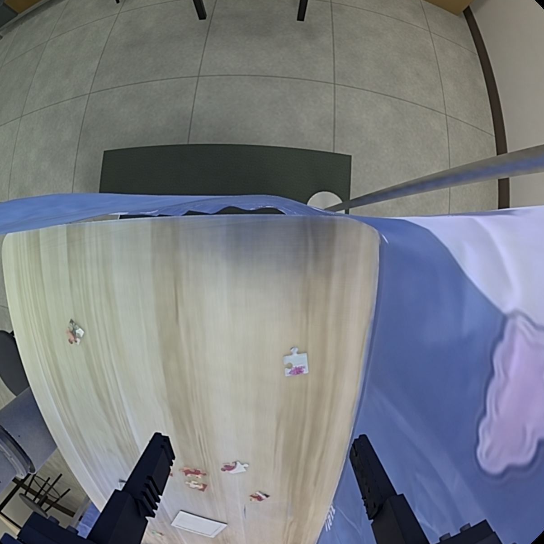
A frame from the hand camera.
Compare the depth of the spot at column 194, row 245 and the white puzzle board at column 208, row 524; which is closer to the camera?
spot at column 194, row 245
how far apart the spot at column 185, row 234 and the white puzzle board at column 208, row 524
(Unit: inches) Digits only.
24.6
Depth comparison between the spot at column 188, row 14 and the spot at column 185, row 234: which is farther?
spot at column 188, row 14
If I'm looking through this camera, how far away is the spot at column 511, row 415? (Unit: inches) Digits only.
3.0
